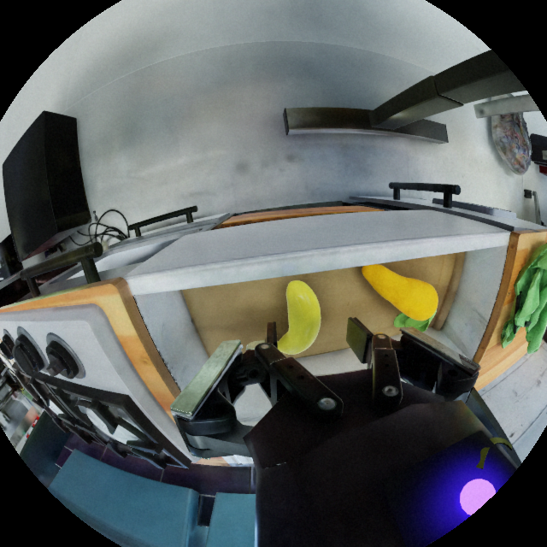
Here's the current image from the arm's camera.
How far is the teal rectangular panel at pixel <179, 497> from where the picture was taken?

It's roughly 5.4 inches from the lens.

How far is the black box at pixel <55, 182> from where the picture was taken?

It's roughly 15.9 inches from the lens.

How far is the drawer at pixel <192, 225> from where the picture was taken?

It's roughly 18.1 inches from the lens.

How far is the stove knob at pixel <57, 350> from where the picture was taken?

It's roughly 3.9 inches from the lens.

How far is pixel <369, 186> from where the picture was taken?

It's roughly 24.5 inches from the lens.

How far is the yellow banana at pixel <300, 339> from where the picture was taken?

It's roughly 7.4 inches from the lens.

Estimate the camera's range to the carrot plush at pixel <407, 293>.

7.1 inches from the camera.

